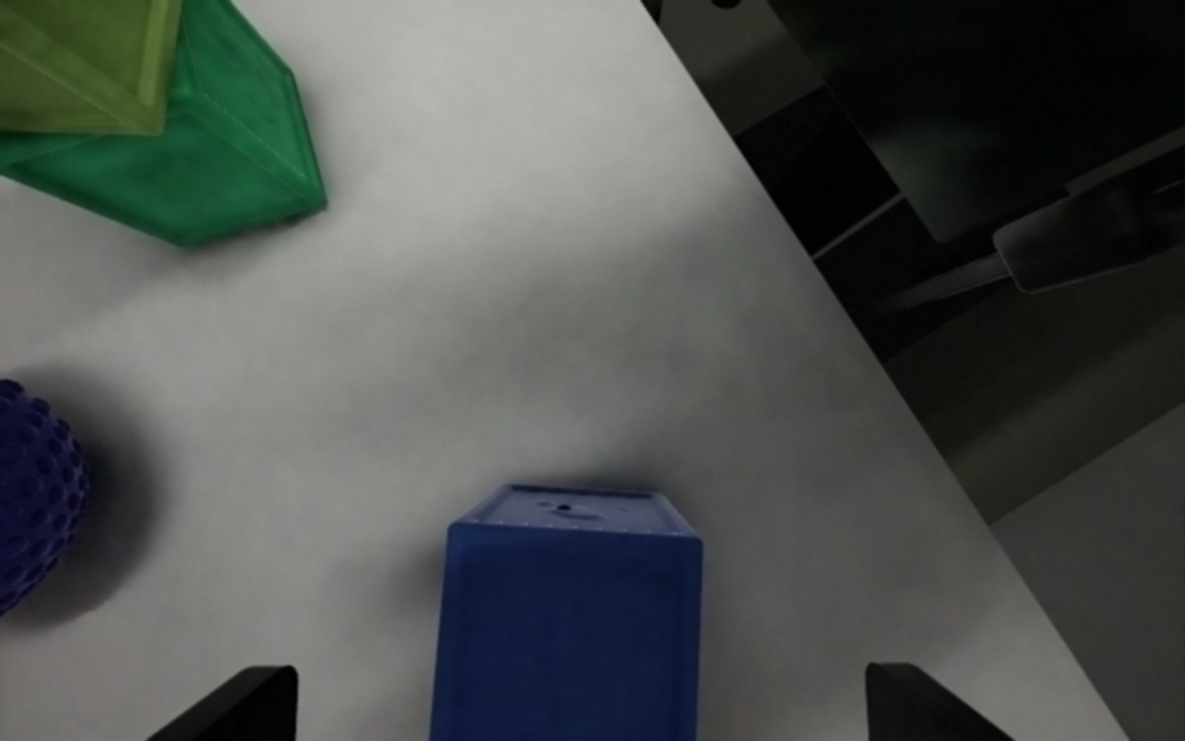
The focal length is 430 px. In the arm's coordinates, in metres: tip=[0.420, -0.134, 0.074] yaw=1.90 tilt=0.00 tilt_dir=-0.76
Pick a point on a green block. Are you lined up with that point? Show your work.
Green block: pixel (243, 155)
Going straight down, the gripper lands at: (584, 644)
Offset right in the picture ≈ -0.097 m
Offset up in the picture ≈ 0.120 m
Picture right, in the arm's axes = (cos(yaw), sin(yaw)) = (cos(1.90), sin(1.90)) = (-0.323, 0.946)
Picture up, in the arm's axes = (-sin(yaw), cos(yaw)) = (-0.946, -0.323)
Move = offset right × picture right + offset up × picture up = -0.097 × (-0.323, 0.946) + 0.120 × (-0.946, -0.323) = (-0.082, -0.131) m
Goal = tip + move = (0.420, -0.134) + (-0.082, -0.131) = (0.338, -0.265) m
Distance to move = √((-0.082)² + (-0.131)²) = 0.155 m
Lined up (within 0.02 m)? 0.155 ≥ 0.02, so no
